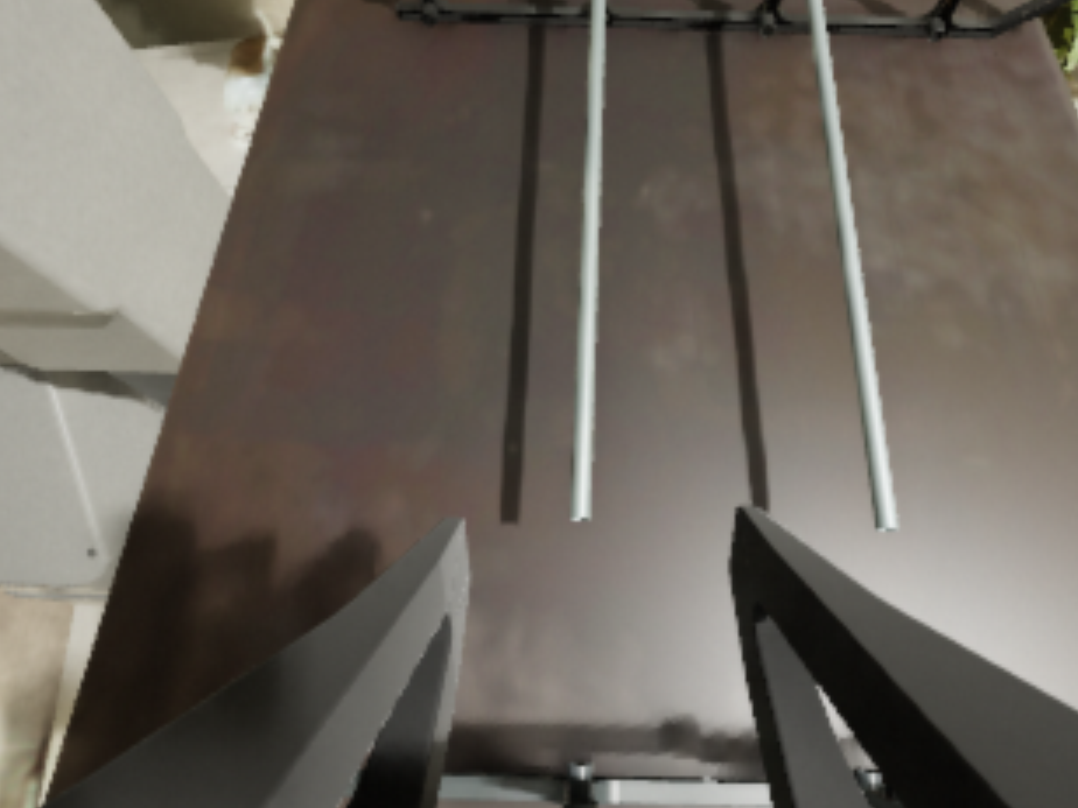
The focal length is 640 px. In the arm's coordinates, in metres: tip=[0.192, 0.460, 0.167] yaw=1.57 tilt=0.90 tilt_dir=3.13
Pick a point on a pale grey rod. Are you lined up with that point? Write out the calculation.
Pale grey rod: pixel (582, 491)
Spot straight below the gripper: (584, 618)
Offset right in the picture: about -0.002 m
Offset up in the picture: about 0.045 m
Picture right, in the arm's axes = (cos(yaw), sin(yaw)) = (cos(1.57), sin(1.57)) = (0.001, 1.000)
Picture up, in the arm's axes = (-sin(yaw), cos(yaw)) = (-1.000, 0.001)
Move = offset right * picture right + offset up * picture up = -0.002 * (0.001, 1.000) + 0.045 * (-1.000, 0.001) = (-0.045, -0.002) m
Target = tip + move = (0.192, 0.460) + (-0.045, -0.002) = (0.147, 0.458) m
Distance to move = sqrt((-0.045)^2 + (-0.002)^2) = 0.045 m
Lined up (within 0.02 m)? 0.045 >= 0.02, so no
